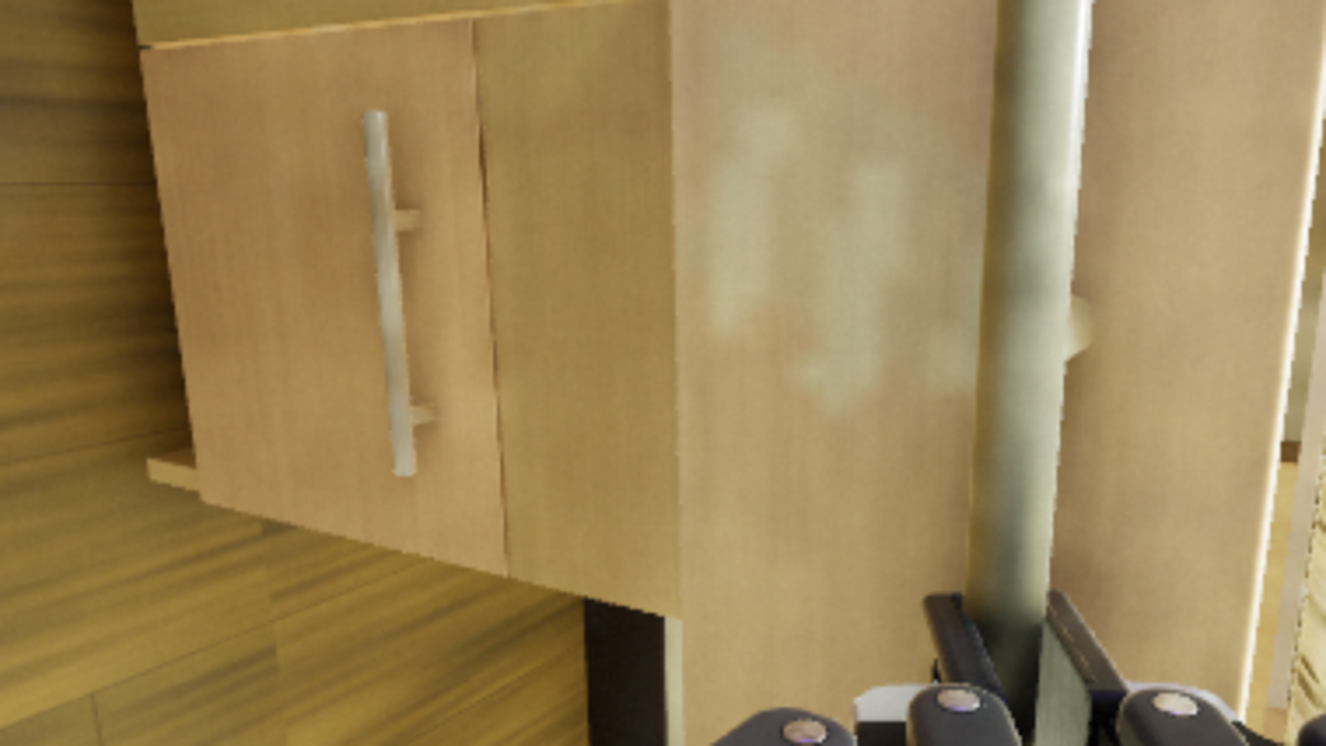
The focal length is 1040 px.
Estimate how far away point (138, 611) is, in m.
0.822
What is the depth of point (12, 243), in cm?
71.4
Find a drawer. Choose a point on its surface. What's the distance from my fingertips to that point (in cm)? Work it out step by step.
Where the fingertips would meet: at (988, 647), depth ≈ 16.7 cm
Drawer: at (267, 173), depth ≈ 64.1 cm
Ahead = object depth − fingertip depth = 64.1 − 16.7 = 47.4 cm
Right of the fingertips ≈ -34.0 cm
Down from the fingertips ≈ -20.1 cm
Distance = √(ahead² + right² + down²) = √(47.4² + (-34.0)² + (-20.1)²) = 61.7 cm
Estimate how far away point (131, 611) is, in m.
0.818
